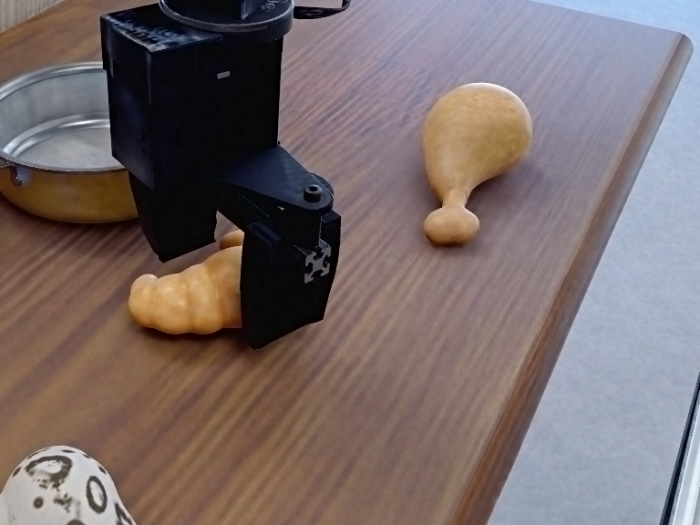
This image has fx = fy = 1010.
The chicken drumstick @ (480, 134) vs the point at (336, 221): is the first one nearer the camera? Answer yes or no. No.
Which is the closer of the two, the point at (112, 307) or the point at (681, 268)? point at (112, 307)
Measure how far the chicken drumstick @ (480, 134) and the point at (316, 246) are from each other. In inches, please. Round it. 6
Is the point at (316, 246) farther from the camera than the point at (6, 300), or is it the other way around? point at (6, 300)
